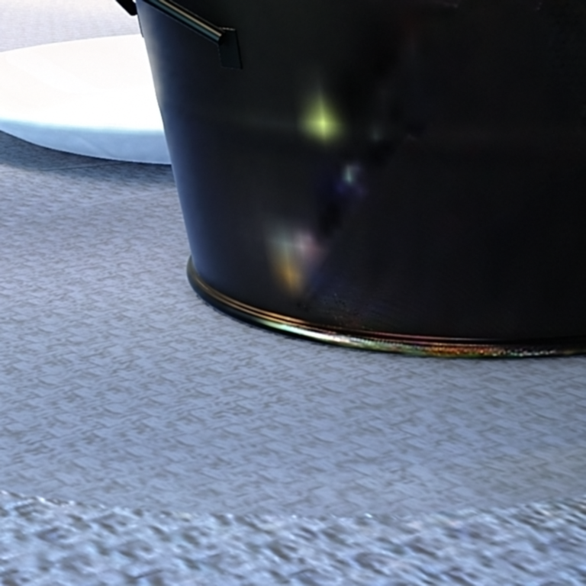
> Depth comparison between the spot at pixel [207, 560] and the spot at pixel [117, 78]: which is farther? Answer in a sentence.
The spot at pixel [117, 78] is further away.
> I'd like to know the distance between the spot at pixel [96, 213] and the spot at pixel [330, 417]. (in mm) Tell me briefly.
Approximately 174 millimeters.
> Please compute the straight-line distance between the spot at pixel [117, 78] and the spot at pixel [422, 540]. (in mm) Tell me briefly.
Around 443 millimeters.
